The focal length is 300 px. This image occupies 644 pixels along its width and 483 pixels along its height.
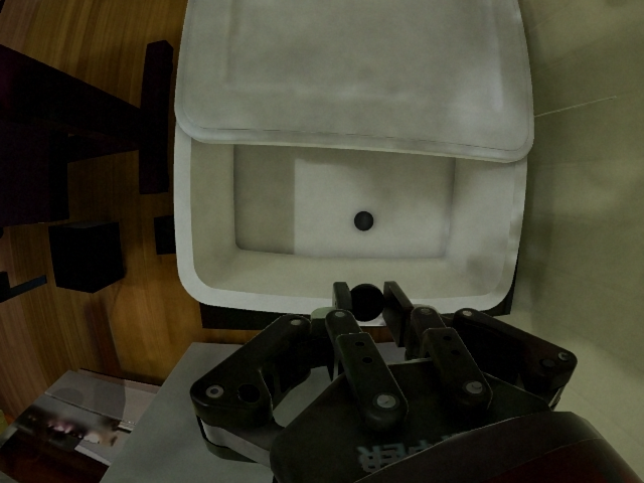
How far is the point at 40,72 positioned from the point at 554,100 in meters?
0.799

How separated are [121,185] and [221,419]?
40.20 inches

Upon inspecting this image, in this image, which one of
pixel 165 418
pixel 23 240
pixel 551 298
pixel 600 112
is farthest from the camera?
pixel 23 240

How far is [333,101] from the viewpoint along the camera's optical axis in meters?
0.270

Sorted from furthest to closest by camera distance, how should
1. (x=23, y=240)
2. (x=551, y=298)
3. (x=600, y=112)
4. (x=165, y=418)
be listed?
(x=23, y=240) → (x=165, y=418) → (x=551, y=298) → (x=600, y=112)

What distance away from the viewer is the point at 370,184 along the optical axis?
0.430 meters

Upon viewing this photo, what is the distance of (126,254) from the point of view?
873mm

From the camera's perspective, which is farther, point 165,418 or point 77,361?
point 77,361

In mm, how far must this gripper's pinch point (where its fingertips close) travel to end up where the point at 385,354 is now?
752

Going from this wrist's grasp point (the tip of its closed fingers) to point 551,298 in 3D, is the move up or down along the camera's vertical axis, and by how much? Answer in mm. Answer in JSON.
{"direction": "down", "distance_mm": 60}

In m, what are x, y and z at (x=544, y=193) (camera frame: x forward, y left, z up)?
(0.404, -0.369, 0.079)

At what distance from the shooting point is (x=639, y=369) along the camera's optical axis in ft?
0.642

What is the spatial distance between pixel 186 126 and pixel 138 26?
0.955 m

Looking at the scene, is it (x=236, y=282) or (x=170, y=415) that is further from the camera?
(x=170, y=415)

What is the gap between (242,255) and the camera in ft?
1.354

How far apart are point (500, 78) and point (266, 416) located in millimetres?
379

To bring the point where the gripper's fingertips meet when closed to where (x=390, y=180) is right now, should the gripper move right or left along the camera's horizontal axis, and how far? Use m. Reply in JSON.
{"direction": "right", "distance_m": 0.076}

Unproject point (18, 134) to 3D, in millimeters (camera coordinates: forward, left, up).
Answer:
(568, 954, 337)

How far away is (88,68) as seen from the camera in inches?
29.74

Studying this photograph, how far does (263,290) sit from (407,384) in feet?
0.851

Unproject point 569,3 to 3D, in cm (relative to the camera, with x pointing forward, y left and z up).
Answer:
(24.5, -37.4, 36.0)

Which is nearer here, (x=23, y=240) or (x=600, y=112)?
(x=600, y=112)

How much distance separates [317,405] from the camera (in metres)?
0.075

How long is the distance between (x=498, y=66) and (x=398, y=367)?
35.3 cm

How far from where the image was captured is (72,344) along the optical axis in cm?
91.5

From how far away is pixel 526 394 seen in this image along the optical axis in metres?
0.070

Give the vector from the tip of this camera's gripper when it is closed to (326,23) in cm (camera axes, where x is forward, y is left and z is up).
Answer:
(9.3, 1.9, 26.1)
